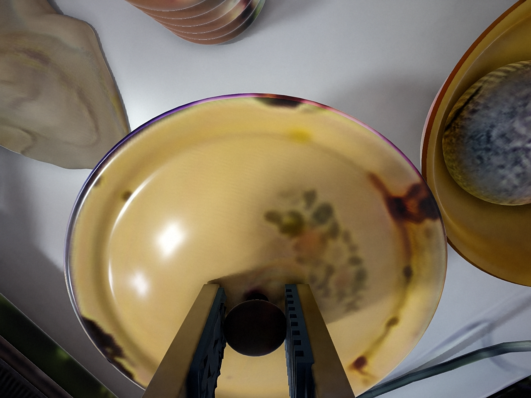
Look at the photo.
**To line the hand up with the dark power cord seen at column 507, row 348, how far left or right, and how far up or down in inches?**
right by 6.6 / down by 2.8

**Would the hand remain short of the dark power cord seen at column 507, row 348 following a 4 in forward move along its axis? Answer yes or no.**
No

